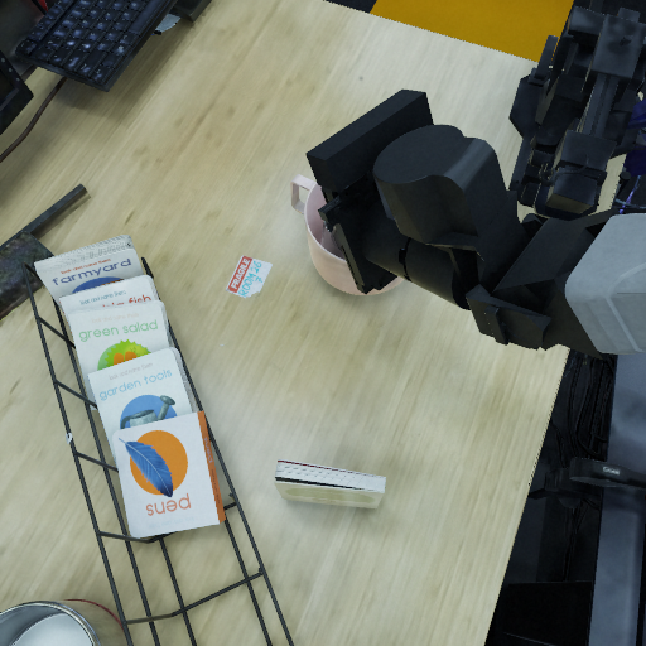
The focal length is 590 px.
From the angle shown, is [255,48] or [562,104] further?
[255,48]

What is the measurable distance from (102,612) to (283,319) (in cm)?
31.8

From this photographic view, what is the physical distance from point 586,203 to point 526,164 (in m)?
0.167

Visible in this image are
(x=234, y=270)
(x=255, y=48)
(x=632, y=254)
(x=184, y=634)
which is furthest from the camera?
(x=255, y=48)

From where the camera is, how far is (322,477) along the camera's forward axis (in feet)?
1.542

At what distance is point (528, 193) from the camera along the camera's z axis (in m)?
0.684

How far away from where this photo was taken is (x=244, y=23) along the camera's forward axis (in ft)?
2.710

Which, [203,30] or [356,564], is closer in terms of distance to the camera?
[356,564]

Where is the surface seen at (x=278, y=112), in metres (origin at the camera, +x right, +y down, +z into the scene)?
(-0.058, -0.270, 0.757)

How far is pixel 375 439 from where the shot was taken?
58.2cm

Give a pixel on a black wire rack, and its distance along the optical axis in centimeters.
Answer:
(41, 319), 52.3 centimeters

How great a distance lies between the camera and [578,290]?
1.011 feet

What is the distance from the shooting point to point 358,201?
449 millimetres

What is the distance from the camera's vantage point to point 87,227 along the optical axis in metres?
0.689

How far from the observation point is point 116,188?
712 mm

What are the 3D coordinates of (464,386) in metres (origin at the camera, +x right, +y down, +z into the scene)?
(0.145, 0.065, 0.603)

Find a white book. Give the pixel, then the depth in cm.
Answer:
(340, 481), 46.9 cm

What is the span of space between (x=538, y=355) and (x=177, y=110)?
535mm

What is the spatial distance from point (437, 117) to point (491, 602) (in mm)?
557
